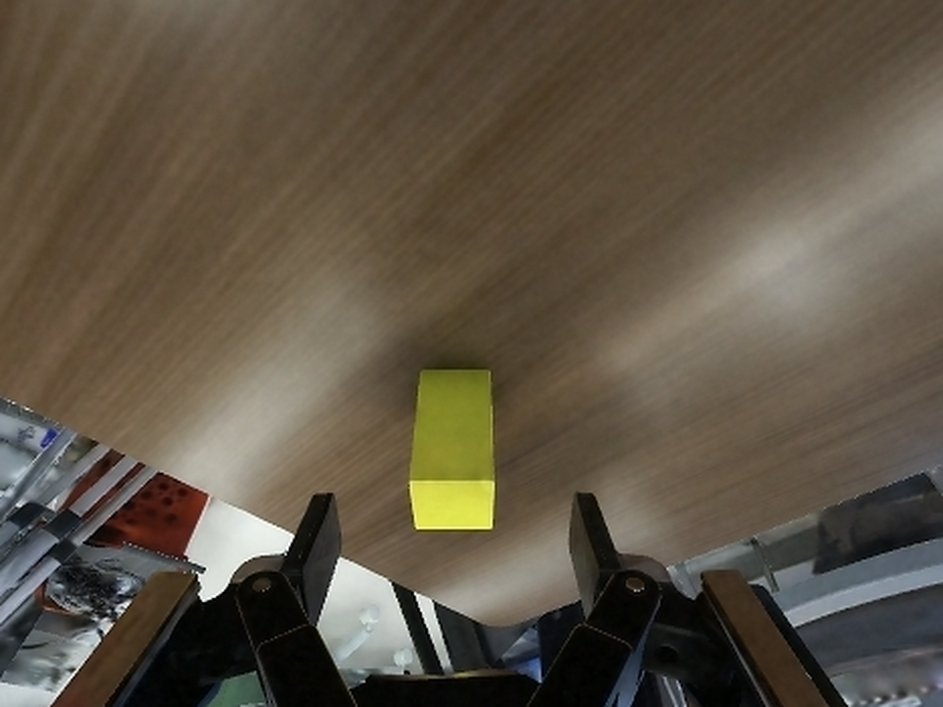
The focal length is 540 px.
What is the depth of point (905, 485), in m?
1.43
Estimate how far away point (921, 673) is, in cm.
79.0
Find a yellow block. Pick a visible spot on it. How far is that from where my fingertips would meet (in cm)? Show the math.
Where the fingertips would meet: at (455, 503), depth ≈ 17.9 cm
Yellow block: at (445, 491), depth ≈ 18.6 cm
Ahead = object depth - fingertip depth = 18.6 - 17.9 = 0.7 cm
Right of the fingertips ≈ -0.4 cm
Down from the fingertips ≈ -0.3 cm
Total distance = sqrt(ahead^2 + right^2 + down^2) = sqrt(0.7^2 + (-0.4)^2 + (-0.3)^2) = 0.9 cm
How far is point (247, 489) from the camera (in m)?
0.28
